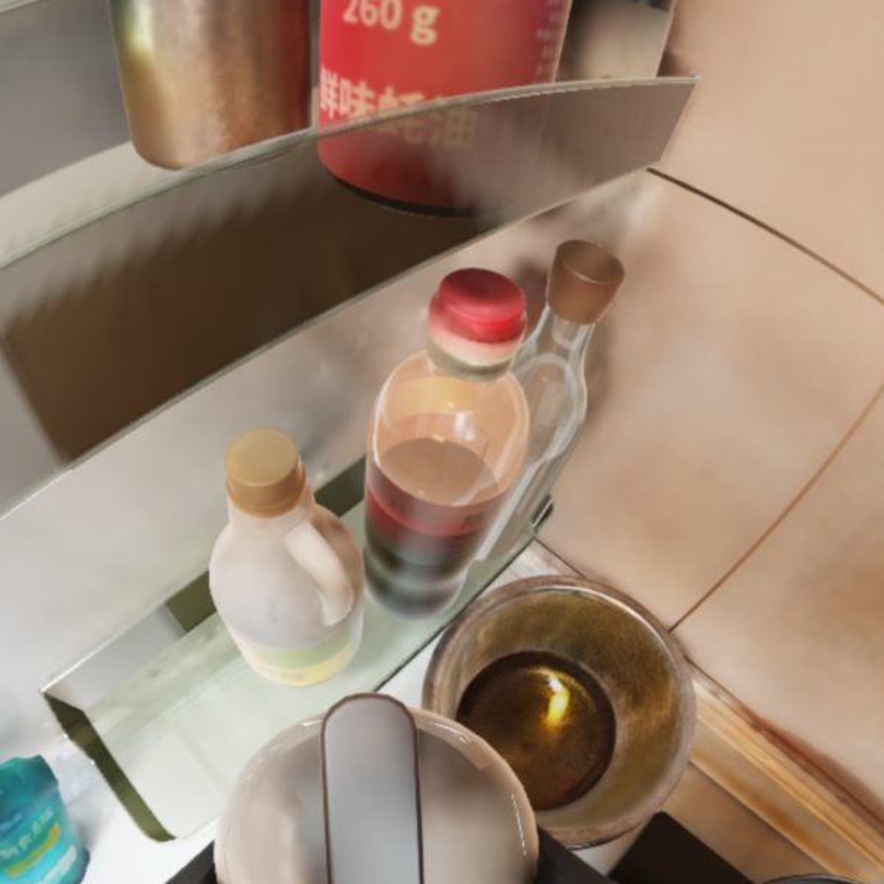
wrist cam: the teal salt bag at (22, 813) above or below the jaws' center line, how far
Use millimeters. 163mm down
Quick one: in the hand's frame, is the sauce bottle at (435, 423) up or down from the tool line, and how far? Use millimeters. 87mm up
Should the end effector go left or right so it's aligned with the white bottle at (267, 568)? left
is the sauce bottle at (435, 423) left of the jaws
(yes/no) no
